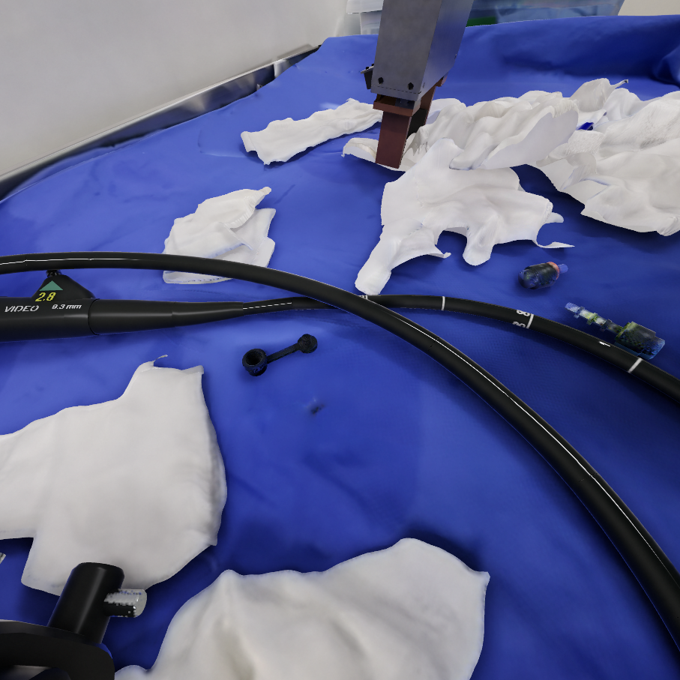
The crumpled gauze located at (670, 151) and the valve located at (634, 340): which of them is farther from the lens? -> crumpled gauze
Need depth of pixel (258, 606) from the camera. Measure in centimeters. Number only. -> 14.2
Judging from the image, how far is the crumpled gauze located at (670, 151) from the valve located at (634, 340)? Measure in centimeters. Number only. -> 20.3
